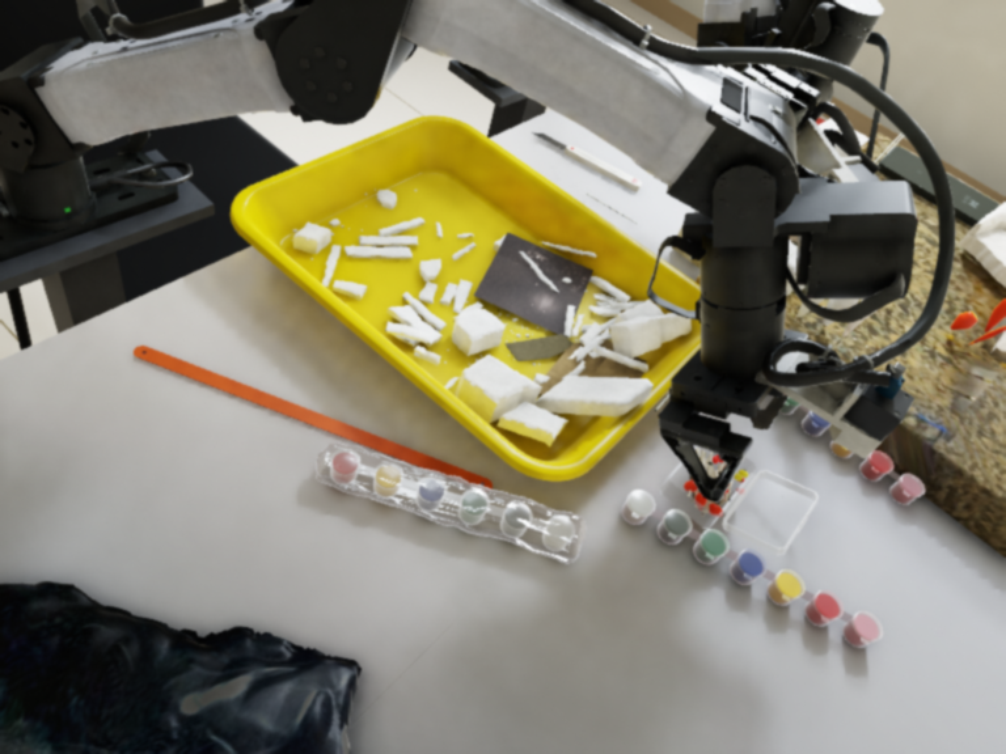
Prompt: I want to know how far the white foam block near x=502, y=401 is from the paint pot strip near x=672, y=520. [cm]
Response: 16.3 centimeters

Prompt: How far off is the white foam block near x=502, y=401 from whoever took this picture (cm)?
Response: 61.9 centimeters

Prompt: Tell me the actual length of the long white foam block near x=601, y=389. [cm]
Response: 8.5 centimeters

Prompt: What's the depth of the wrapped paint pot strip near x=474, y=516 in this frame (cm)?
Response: 55.5 centimeters

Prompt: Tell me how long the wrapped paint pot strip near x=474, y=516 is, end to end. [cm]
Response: 20.3 centimeters

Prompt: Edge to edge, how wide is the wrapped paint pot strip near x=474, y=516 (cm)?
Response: 3.7 centimeters

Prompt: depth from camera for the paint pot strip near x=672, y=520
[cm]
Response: 59.4 centimeters

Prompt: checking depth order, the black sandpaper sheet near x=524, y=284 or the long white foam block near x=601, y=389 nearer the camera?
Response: the long white foam block

